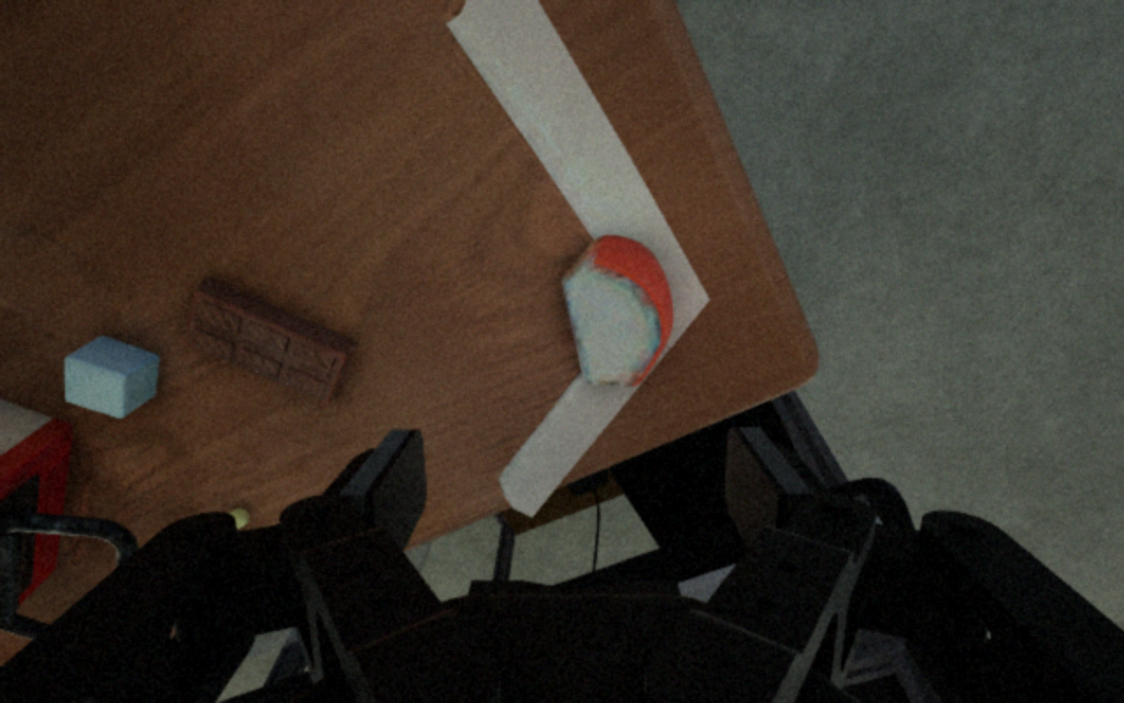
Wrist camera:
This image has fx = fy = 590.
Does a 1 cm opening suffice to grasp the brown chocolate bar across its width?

No

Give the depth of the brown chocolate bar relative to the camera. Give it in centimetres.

25.3

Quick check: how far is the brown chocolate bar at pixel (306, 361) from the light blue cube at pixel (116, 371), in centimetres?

7.8

